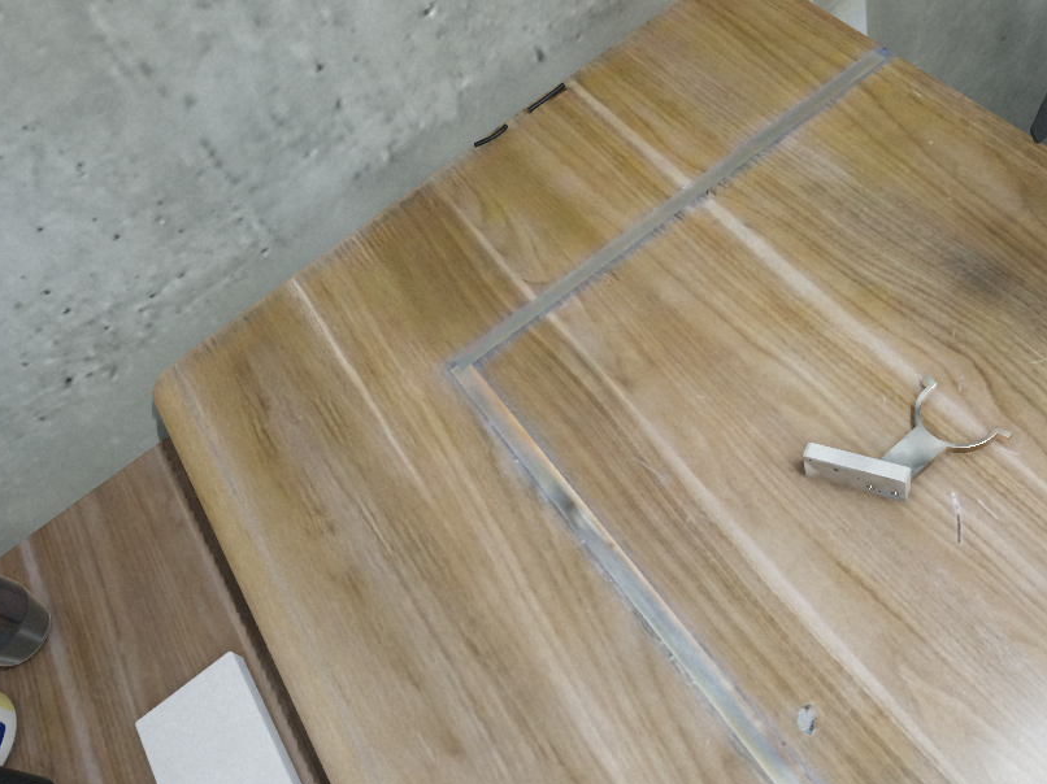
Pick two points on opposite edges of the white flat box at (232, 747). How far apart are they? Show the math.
Actual size ~ 10.9 cm
Opposite edges: (157, 783), (275, 728)
Size in pixels = sqrt((275 - 157)**2 + (783 - 728)**2) = 130 px
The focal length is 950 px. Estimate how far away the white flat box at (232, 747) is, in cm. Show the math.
Depth = focal length * actual size / size in pixels = 950 * 10.9 / 130 = 79.7 cm
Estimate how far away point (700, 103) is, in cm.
89.6
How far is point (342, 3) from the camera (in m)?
0.802
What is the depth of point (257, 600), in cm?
78.6
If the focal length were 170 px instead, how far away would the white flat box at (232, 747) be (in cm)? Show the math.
Depth = focal length * actual size / size in pixels = 170 * 10.9 / 130 = 14.3 cm
